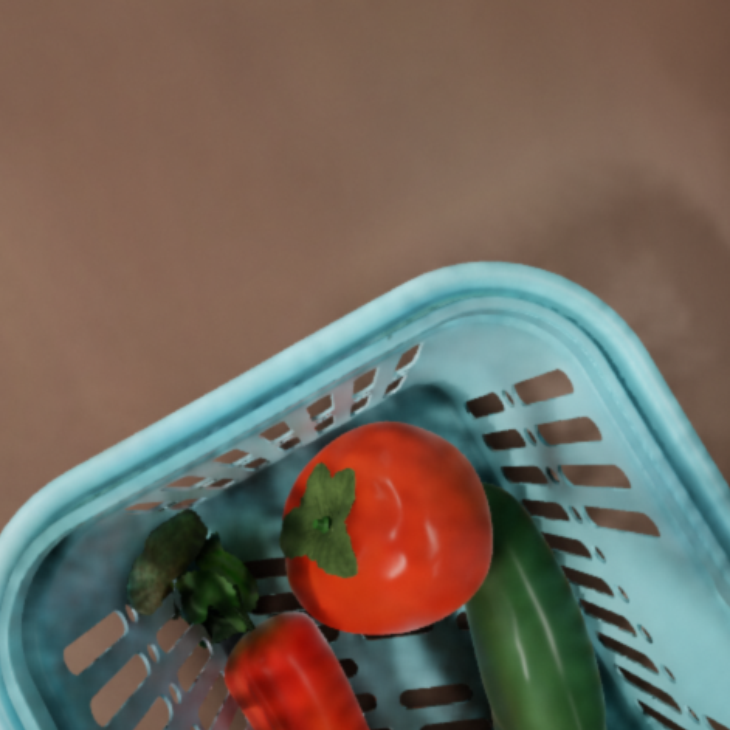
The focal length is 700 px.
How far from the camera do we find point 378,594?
0.798 ft

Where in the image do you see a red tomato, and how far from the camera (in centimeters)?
(405,504), 24.4 centimeters

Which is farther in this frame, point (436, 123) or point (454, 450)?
point (436, 123)

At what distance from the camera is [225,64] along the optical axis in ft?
1.158

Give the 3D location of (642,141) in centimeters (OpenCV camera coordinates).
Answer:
(13.8, -11.1, 36.2)

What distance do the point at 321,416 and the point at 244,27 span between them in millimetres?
220

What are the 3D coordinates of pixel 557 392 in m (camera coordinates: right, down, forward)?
(0.093, 0.014, 0.344)

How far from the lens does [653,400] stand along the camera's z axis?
188 mm

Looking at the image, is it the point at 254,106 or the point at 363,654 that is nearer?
the point at 363,654

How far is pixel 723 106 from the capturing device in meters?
0.367

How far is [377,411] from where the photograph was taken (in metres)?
0.334

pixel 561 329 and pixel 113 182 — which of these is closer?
pixel 561 329

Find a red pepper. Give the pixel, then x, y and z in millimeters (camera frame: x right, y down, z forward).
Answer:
[278,673], at (-35, 124, 272)

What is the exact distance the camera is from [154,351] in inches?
13.12

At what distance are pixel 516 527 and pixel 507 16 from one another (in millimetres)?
255

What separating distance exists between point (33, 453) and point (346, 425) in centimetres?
15.1

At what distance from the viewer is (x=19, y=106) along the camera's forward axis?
0.344m

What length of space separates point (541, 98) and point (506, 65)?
0.080 feet

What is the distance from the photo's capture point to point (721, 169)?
363 mm
